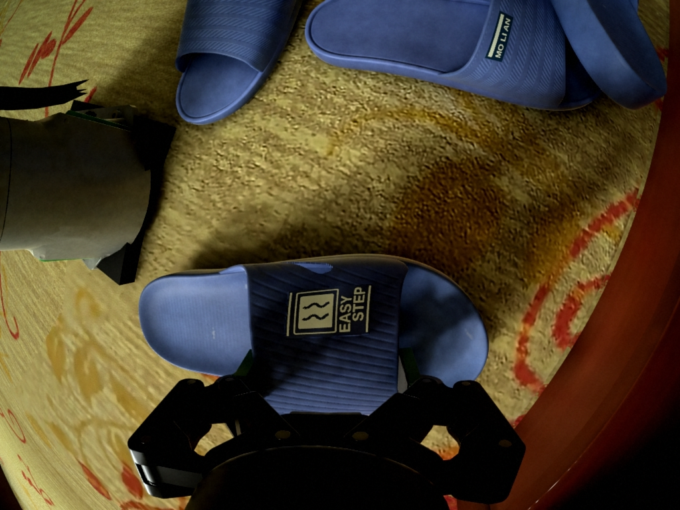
Estimate how far pixel (492, 348) lies from the blue sandal near (613, 47) in the physical scene.
~0.234 m
So how far away from us is the blue sandal near (613, 47) in this picture?
~0.114 m
what depth is pixel (246, 61) at
~0.220 m
Tell me how far into the scene pixel (157, 242) sits, measured from the camera.
~0.288 m
